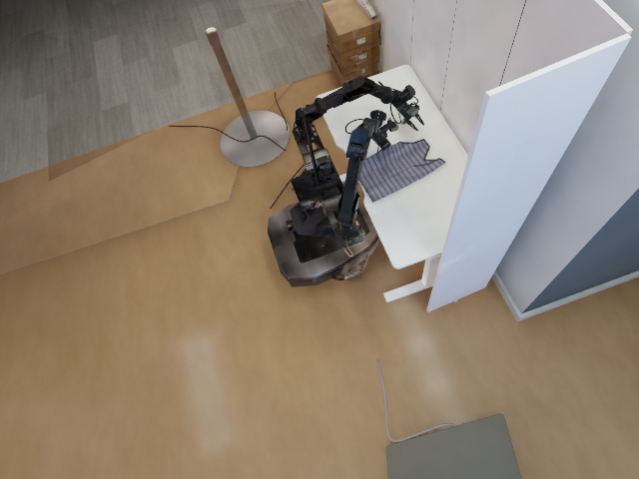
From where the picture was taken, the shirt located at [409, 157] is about seven feet away.
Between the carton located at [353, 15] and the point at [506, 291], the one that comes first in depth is the point at [506, 291].
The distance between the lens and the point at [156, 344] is nine feet.
